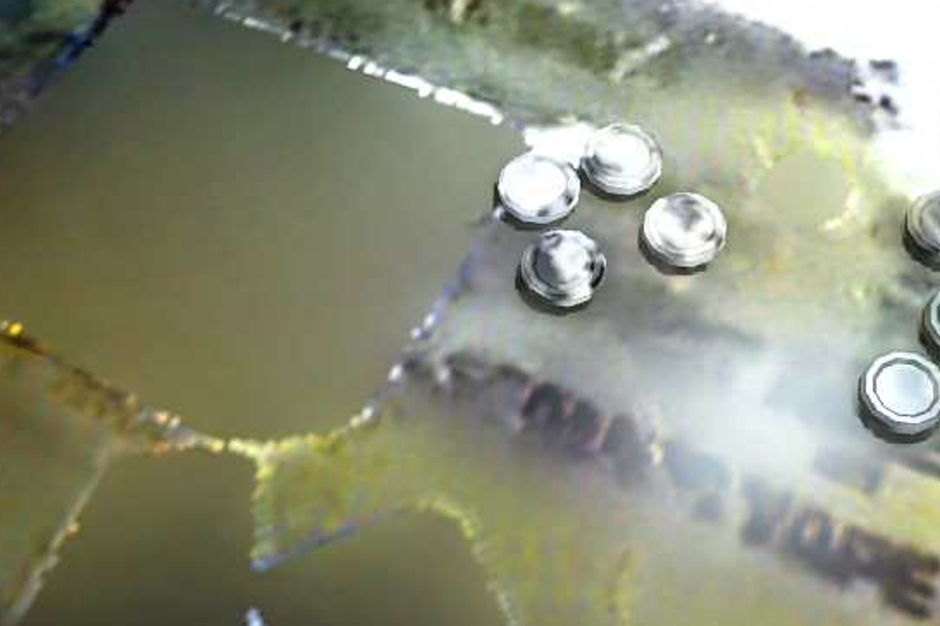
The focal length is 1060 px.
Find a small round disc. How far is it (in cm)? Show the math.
Pixel: (904, 408)
Edges: (880, 426), (926, 357)
Apparent size = √((926 − 880)² + (426 − 357)²) = 83 px
Real size ≈ 1.0 cm
Depth = focal length × real size / apparent size = 1060 × 1.0 / 83 = 12.8 cm
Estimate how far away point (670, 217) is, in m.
0.133
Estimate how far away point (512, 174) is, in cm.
13.5
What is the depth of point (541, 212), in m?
0.133
